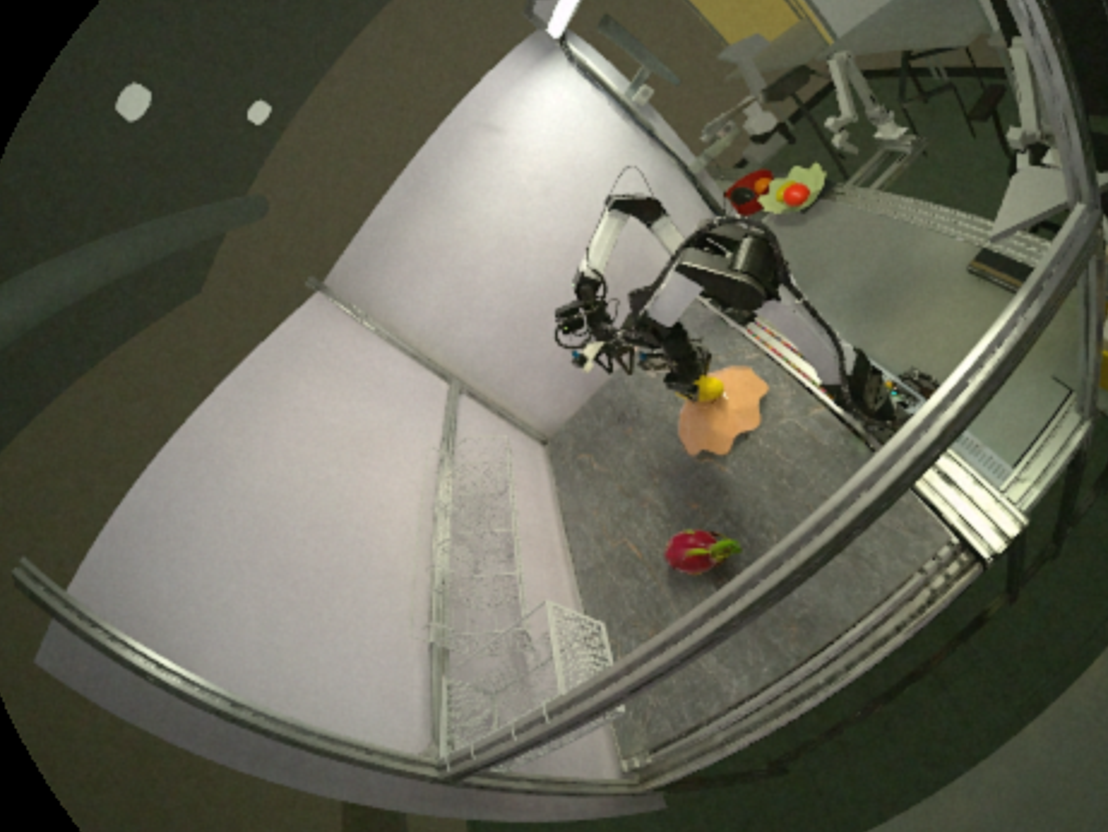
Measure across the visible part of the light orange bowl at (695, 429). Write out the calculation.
Real span ≈ 23.4 cm
Opposite edges: (685, 448), (756, 376)
Apparent span = √((756 − 685)² + (448 − 376)²) = 101 px
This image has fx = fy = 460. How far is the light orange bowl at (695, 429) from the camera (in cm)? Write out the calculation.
Depth = focal length × real span / apparent span = 460 × 23.4 / 101 = 106.6 cm
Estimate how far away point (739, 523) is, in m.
0.848
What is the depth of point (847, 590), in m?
0.617
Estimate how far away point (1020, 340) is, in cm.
24.7
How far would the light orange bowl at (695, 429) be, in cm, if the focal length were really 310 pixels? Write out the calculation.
Depth = focal length × real span / apparent span = 310 × 23.4 / 101 = 71.8 cm
